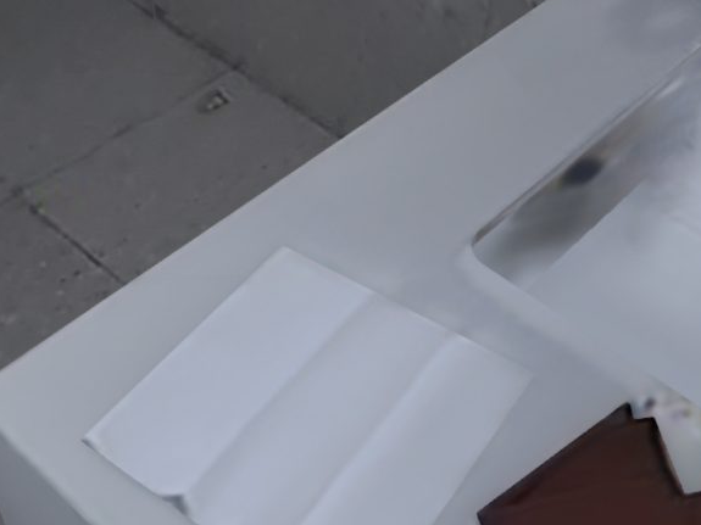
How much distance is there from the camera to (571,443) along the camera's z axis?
67.6 cm

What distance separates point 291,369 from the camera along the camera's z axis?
708mm

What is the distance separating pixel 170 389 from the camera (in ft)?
2.27

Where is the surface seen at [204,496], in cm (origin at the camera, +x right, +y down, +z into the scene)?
(-8.9, 14.3, 64.0)

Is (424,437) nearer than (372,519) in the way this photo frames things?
No

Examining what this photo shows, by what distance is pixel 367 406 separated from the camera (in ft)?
2.27

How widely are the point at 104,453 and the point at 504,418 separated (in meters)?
0.26

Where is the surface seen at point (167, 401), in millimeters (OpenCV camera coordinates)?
(-119, 91, 686)

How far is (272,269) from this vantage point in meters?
0.77

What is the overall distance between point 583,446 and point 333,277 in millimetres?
220

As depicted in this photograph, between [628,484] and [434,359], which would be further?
[434,359]

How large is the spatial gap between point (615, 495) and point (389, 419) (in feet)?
0.50

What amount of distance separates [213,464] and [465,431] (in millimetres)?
163

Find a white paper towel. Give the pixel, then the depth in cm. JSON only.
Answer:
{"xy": [248, 417], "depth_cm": 68.0}

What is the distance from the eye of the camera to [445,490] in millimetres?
650

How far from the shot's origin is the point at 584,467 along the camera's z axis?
66.4cm

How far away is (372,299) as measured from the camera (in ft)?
2.48

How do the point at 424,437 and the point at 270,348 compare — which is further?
the point at 270,348
